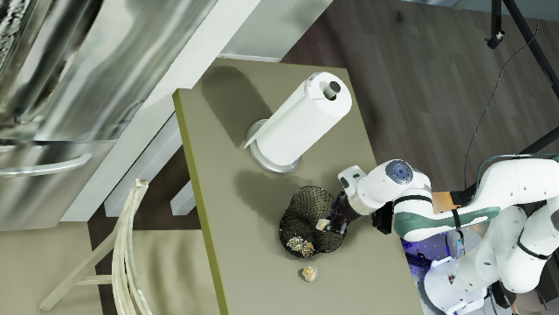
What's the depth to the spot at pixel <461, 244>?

approximately 9.2 feet

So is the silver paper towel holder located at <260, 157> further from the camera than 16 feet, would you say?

no

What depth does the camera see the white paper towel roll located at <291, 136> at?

approximately 8.0 feet

